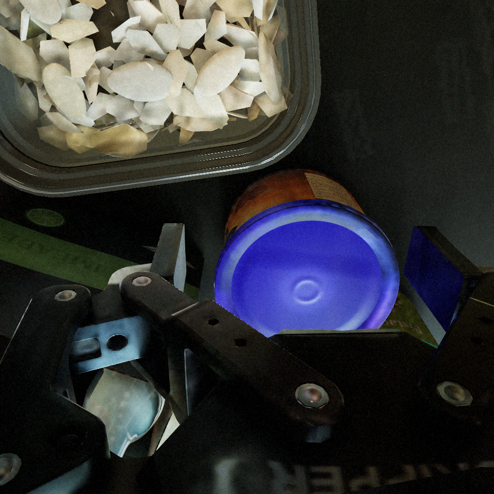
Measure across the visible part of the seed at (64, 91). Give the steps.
Physical span ≈ 1.4 cm
Opposite edges: (53, 100), (78, 82)
Apparent span = sqrt((78 - 53)^2 + (100 - 82)^2) = 31 px
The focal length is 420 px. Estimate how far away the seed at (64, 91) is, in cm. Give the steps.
Depth = focal length * physical span / apparent span = 420 * 1.4 / 31 = 19.0 cm
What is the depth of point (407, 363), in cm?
9.1
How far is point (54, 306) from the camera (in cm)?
10.2
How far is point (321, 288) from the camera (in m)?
0.202
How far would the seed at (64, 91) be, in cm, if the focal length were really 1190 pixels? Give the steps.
Depth = focal length * physical span / apparent span = 1190 * 1.4 / 31 = 53.7 cm
